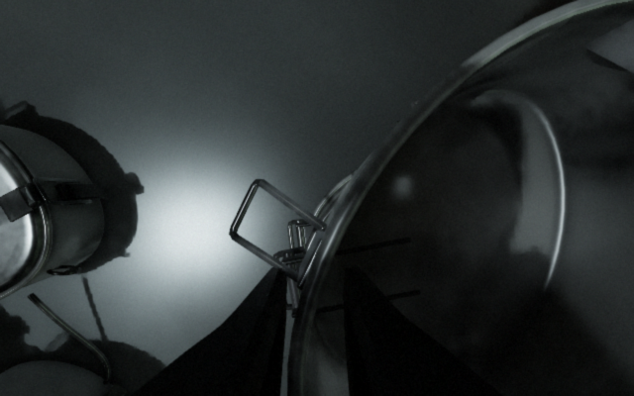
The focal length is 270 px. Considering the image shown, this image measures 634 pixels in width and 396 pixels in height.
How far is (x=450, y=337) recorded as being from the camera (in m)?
0.132

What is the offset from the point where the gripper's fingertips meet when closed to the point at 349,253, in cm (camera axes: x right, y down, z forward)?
(1.6, -0.3, 3.2)

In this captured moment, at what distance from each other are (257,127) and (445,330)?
22.5 cm

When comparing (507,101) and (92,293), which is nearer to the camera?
(507,101)

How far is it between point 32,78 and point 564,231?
432mm

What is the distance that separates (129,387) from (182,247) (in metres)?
0.154

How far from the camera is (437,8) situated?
263mm

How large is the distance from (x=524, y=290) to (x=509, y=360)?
0.112ft

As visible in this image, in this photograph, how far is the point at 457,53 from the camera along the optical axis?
0.265 m

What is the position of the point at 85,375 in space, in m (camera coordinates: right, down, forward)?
(-0.226, 0.174, 0.264)

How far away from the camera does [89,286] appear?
0.269m

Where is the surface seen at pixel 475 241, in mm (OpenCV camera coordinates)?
(76, 21, 130)

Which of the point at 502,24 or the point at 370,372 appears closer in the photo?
the point at 370,372

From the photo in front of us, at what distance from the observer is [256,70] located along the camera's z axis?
262 millimetres

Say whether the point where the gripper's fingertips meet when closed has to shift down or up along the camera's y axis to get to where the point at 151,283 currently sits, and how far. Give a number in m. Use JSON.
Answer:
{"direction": "down", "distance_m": 0.056}

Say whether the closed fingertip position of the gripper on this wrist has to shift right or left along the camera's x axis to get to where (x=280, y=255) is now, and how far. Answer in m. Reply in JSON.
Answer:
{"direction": "left", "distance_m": 0.018}

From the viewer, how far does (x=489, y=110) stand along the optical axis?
5.01 inches

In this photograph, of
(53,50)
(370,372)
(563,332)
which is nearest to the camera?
(370,372)

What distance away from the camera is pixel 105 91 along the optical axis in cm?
26.0

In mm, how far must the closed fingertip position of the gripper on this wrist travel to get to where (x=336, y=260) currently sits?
34

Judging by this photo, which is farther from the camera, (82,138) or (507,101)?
(82,138)

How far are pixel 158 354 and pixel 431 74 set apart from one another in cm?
39.3

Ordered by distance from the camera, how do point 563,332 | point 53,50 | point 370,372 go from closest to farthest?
1. point 370,372
2. point 563,332
3. point 53,50

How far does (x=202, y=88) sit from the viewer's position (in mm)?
262

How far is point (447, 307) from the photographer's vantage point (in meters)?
0.131

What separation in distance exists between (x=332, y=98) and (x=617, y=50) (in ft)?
0.668

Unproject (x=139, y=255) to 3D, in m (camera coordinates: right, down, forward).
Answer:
(-0.177, 0.058, 0.268)
